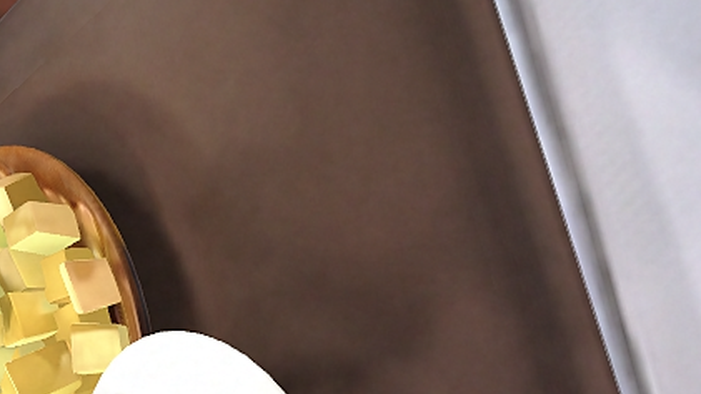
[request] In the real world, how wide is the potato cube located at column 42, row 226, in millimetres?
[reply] 30 millimetres
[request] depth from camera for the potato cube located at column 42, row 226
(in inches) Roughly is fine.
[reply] Maybe 9 inches.
